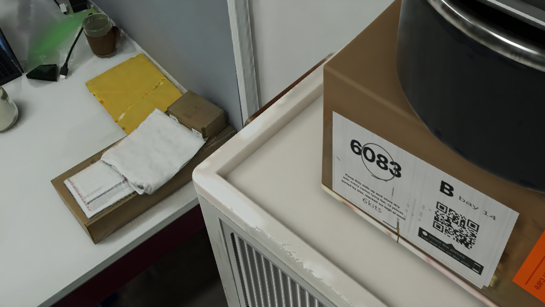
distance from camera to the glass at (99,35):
1854 mm
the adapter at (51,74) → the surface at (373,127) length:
1618 mm
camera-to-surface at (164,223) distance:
1549 mm
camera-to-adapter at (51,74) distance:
1872 mm
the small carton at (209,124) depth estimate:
1556 mm
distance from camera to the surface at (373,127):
452 mm
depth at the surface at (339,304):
508 mm
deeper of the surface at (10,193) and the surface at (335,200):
The surface at (10,193)
